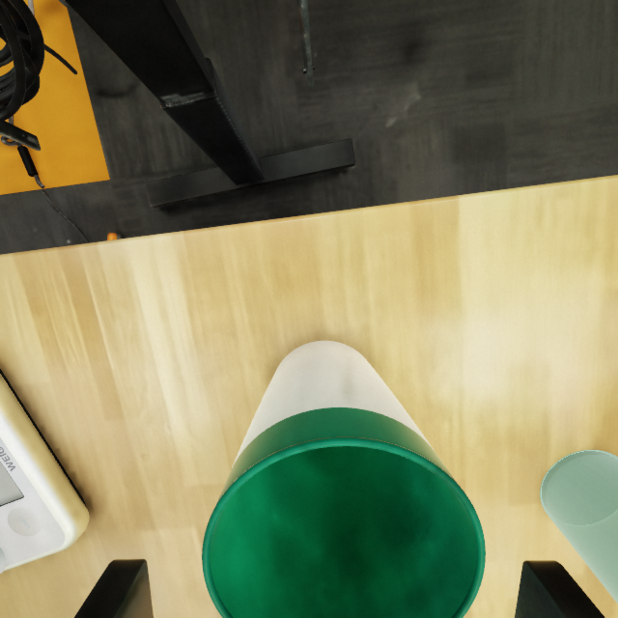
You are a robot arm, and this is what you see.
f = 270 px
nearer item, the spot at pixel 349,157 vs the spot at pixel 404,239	The spot at pixel 404,239
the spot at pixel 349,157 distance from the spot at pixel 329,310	29.6 inches
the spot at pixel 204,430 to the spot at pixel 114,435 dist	2.3 inches
